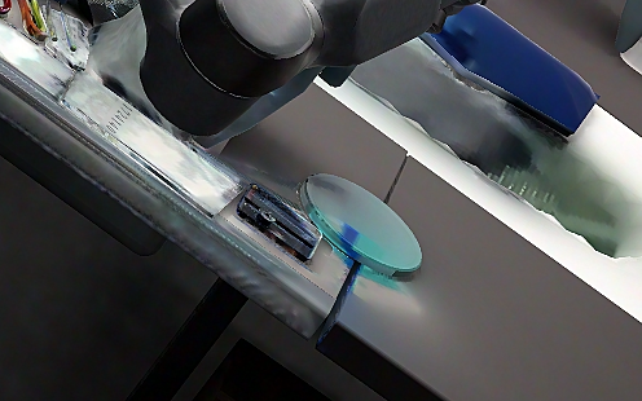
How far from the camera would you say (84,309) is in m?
3.649

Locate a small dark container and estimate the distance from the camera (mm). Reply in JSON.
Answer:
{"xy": [286, 227], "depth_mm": 3123}

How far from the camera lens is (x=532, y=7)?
4149mm

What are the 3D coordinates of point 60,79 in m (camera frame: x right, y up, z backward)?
(-0.264, 0.123, -3.088)

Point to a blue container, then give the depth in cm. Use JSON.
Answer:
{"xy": [548, 83], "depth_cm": 383.4}

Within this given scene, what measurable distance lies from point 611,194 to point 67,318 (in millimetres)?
700

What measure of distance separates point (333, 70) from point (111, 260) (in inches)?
23.20

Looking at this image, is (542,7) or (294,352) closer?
(294,352)

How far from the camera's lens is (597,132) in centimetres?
392.1

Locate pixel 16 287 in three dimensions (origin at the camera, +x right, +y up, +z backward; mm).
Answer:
(-366, -105, -3658)

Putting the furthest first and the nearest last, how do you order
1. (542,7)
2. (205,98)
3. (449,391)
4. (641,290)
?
(542,7), (641,290), (449,391), (205,98)

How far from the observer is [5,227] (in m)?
3.631

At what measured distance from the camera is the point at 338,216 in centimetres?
320.9

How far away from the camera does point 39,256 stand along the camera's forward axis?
3636 mm

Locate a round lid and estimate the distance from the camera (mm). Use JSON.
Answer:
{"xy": [372, 219], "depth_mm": 3255}

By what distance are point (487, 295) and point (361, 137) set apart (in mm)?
257

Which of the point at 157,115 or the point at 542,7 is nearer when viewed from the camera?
the point at 157,115

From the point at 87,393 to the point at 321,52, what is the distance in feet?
4.197

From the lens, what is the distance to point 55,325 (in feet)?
12.026

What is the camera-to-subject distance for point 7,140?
3155 mm
